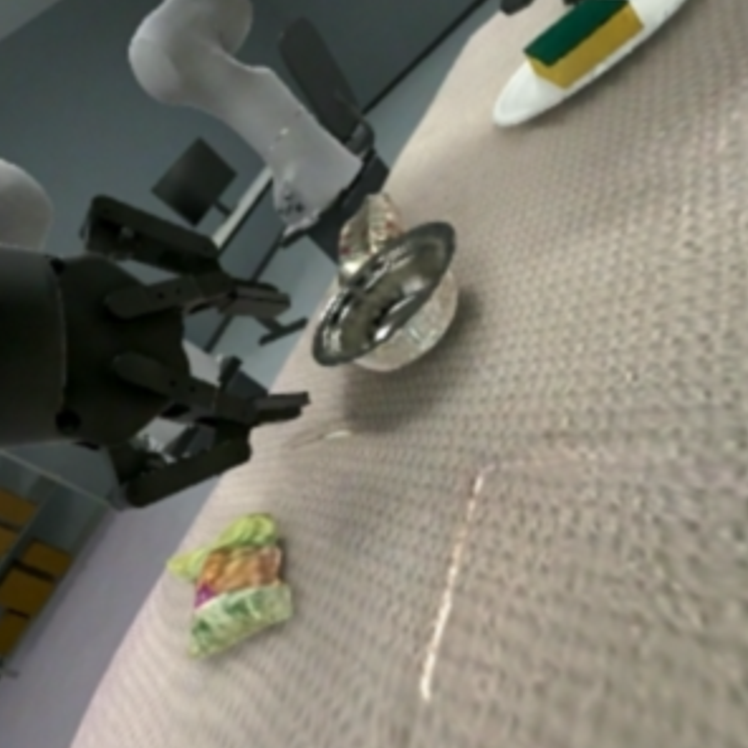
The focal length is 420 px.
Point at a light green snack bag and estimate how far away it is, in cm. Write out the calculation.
Location: (226, 592)
Opposite edges: (219, 535), (242, 638)
Span in pixels = √((242 − 219)² + (638 − 535)²) = 106 px
Physical span ≈ 6.4 cm
Distance from the camera = focal length × physical span / span in pixels = 420 × 6.4 / 106 = 25.4 cm
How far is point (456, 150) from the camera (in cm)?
49.4
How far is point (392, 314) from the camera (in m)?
0.360
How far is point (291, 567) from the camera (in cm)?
27.0
